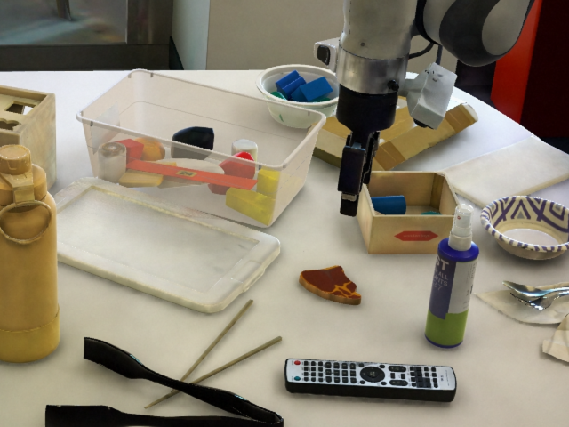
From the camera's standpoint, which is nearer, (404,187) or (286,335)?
(286,335)

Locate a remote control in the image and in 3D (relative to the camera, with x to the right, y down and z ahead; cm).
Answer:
[314, 375], at (3.5, 19.3, 158.1)

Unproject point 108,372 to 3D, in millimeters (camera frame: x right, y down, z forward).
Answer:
(-212, 190, 1589)

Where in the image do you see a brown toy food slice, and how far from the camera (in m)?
(326, 288), 1.761 m

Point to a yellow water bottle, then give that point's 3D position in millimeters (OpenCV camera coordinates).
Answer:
(8,280), at (-319, 78, 1529)

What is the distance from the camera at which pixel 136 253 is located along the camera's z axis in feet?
5.918

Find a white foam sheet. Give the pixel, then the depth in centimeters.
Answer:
(534, 173), 208.9 centimeters

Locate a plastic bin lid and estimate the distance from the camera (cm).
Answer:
(226,254), 181.8 cm

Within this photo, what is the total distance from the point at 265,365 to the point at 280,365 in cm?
1.9

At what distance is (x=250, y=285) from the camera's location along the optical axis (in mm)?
1770

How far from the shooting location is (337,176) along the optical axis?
6.735 ft

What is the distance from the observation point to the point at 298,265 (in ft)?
5.988

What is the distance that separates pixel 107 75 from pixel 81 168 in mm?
340

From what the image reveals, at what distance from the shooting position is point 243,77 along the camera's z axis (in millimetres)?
2339

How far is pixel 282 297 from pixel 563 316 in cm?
37.1

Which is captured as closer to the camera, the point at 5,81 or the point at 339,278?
the point at 339,278

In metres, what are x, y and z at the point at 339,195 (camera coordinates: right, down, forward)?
(0.082, -0.027, 2.003)

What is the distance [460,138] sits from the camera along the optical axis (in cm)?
219.7

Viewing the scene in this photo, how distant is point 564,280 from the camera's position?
1843mm

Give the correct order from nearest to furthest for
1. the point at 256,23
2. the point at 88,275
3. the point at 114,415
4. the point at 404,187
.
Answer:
1. the point at 114,415
2. the point at 88,275
3. the point at 404,187
4. the point at 256,23

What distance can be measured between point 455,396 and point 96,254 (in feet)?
1.727

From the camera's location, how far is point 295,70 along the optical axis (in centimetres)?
221.3
